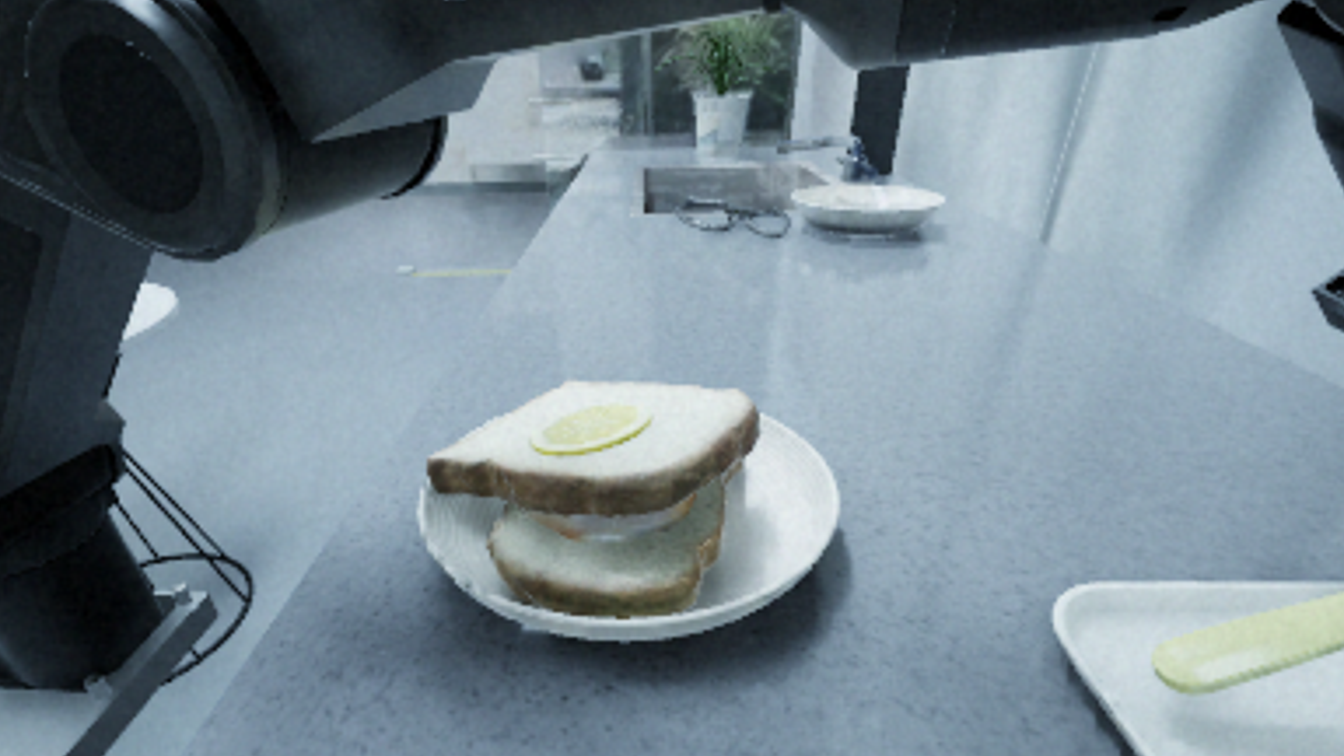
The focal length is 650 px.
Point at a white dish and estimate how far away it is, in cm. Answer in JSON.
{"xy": [876, 222], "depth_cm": 81.6}
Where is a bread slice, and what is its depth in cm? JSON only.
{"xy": [495, 463], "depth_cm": 28.7}
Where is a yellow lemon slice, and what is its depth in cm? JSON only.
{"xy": [551, 435], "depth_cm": 29.7}
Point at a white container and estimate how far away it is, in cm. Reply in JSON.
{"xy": [712, 127], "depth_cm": 159.6}
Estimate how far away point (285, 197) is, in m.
0.164
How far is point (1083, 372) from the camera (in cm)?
47.9
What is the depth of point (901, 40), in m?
0.129
